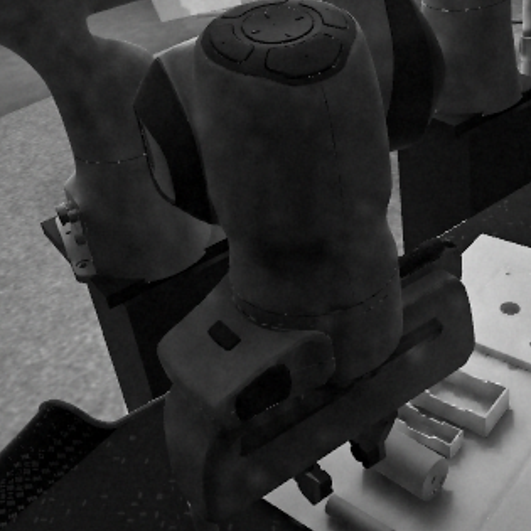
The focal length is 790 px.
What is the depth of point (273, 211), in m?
0.35
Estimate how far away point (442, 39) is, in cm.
101.3
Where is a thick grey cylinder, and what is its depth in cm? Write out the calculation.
Position in the image: (417, 472)
Edges: (400, 485), (424, 445)
Size in the image = sqrt((424 - 400)**2 + (485 - 445)**2) = 47 px
Actual size ~ 3.3 cm
Depth = focal length * actual size / size in the image = 790 * 3.3 / 47 = 55.5 cm
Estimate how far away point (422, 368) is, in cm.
47.0
